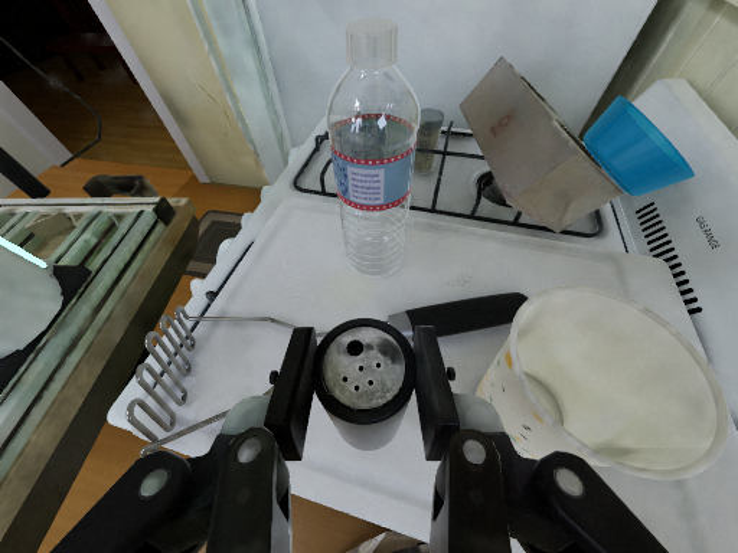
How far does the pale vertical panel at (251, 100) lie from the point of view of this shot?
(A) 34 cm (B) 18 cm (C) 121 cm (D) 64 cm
(D)
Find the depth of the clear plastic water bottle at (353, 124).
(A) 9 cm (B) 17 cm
(B)
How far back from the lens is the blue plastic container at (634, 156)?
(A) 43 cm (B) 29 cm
(B)
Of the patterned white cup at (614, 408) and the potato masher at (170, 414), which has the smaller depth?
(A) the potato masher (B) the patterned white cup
(B)
